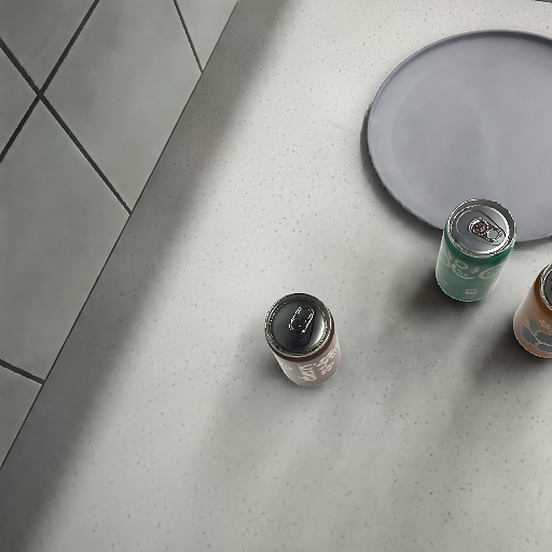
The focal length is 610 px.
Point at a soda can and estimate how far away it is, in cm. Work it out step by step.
Pixel: (301, 319)
Endpoints: (274, 354), (334, 324)
Size in the image = √((334 - 274)² + (354 - 324)²) = 67 px
Physical size ≈ 5.4 cm
Depth = focal length × physical size / size in the image = 610 × 5.4 / 67 = 49.2 cm
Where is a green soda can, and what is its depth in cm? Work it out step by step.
Pixel: (475, 223)
Endpoints: (442, 239), (506, 260)
Size in the image = √((506 - 442)² + (260 - 239)²) = 67 px
Physical size ≈ 5.6 cm
Depth = focal length × physical size / size in the image = 610 × 5.6 / 67 = 51.0 cm
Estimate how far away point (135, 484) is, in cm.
56.4
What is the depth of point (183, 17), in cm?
66.9
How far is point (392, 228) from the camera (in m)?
0.626
